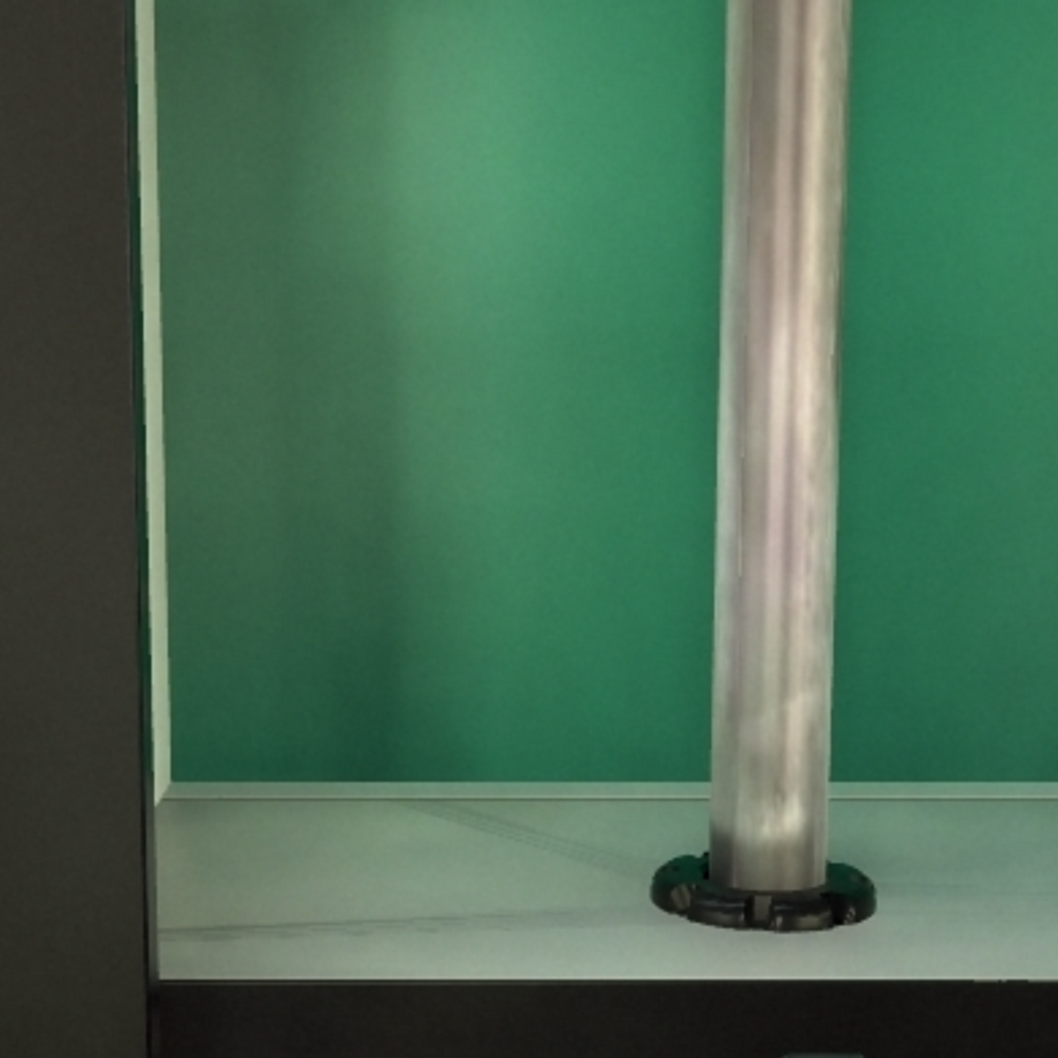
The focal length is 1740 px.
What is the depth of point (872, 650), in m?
0.310
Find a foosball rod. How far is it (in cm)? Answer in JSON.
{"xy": [783, 393], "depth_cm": 22.2}
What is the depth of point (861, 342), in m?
0.303
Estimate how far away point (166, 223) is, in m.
0.301
